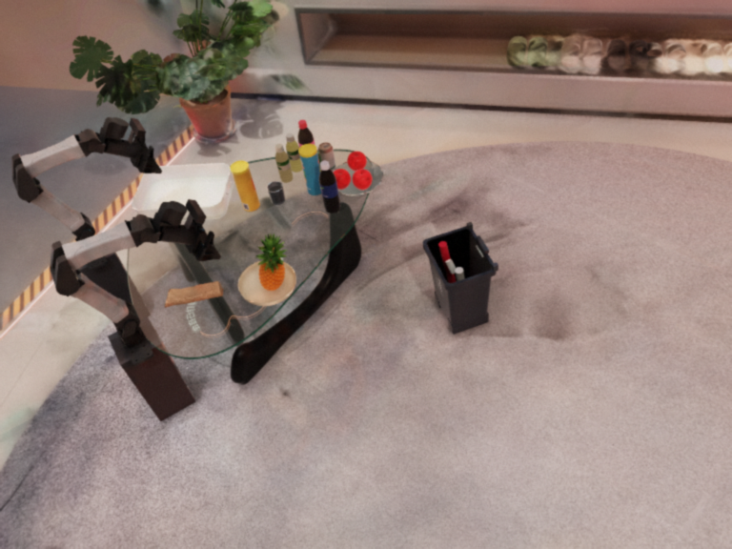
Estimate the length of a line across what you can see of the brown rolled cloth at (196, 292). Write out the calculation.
Physical size ≈ 18.3 cm
Opposite edges: (166, 298), (221, 288)
Size in pixels = √((221 − 166)² + (298 − 288)²) = 56 px
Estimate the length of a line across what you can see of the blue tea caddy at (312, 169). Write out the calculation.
Physical size ≈ 20.7 cm
Opposite edges: (306, 143), (318, 195)
Size in pixels = √((318 − 306)² + (195 − 143)²) = 53 px
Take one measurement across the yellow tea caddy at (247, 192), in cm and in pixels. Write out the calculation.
Physical size ≈ 20.7 cm
Opposite edges: (237, 161), (254, 211)
Size in pixels = √((254 − 237)² + (211 − 161)²) = 53 px
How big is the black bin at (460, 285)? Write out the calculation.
Physical size ≈ 38.8 cm
Opposite edges: (447, 232), (483, 324)
Size in pixels = √((483 − 447)² + (324 − 232)²) = 99 px
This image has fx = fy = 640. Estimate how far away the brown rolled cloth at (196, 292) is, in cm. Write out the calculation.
Depth = focal length × physical size / size in pixels = 640 × 18.3 / 56 = 209.1 cm
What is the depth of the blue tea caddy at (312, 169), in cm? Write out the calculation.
Depth = focal length × physical size / size in pixels = 640 × 20.7 / 53 = 250.0 cm
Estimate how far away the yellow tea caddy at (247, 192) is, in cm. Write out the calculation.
Depth = focal length × physical size / size in pixels = 640 × 20.7 / 53 = 250.0 cm
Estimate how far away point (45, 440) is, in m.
2.318
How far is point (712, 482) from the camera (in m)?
1.991
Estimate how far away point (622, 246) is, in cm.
265.7
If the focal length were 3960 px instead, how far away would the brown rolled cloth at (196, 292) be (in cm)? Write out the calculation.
Depth = focal length × physical size / size in pixels = 3960 × 18.3 / 56 = 1294.1 cm
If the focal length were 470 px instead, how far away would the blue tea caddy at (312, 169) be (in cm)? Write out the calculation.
Depth = focal length × physical size / size in pixels = 470 × 20.7 / 53 = 183.6 cm
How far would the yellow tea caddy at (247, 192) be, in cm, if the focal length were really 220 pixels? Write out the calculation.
Depth = focal length × physical size / size in pixels = 220 × 20.7 / 53 = 85.9 cm
